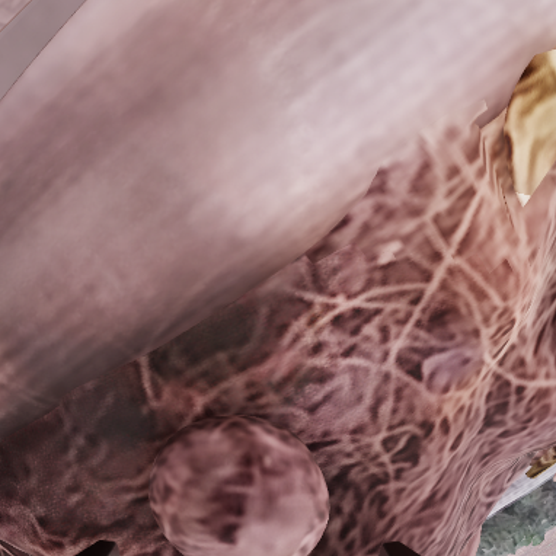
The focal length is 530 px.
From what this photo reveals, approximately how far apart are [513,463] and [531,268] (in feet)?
0.355

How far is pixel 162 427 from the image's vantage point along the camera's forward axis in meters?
0.126

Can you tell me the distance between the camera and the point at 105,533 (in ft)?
0.426

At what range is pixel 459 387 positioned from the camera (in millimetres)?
132

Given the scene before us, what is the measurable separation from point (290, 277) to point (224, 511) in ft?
0.177

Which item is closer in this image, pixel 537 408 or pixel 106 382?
pixel 106 382

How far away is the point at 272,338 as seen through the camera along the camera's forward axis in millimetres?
118

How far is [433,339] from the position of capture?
0.123m

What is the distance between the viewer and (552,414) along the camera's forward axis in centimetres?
15.1

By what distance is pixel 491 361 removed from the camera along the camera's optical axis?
13.3 centimetres

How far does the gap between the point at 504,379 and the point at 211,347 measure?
85 mm

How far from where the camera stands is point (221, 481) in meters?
0.111

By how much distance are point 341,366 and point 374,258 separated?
0.089 feet

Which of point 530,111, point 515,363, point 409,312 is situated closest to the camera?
point 530,111

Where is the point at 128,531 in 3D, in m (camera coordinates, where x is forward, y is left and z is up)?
(0.132, 0.039, -0.071)

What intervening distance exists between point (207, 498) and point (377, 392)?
0.046 metres

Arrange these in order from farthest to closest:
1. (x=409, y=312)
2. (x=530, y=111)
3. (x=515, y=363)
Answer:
(x=515, y=363), (x=409, y=312), (x=530, y=111)

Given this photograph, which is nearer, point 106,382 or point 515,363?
point 106,382

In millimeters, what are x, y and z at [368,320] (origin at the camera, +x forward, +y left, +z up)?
(118, -20, -10)

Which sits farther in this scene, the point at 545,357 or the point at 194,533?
the point at 545,357

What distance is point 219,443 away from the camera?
115 millimetres

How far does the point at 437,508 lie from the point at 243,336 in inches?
3.29

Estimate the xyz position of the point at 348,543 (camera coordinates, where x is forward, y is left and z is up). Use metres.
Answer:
(0.134, -0.020, -0.074)
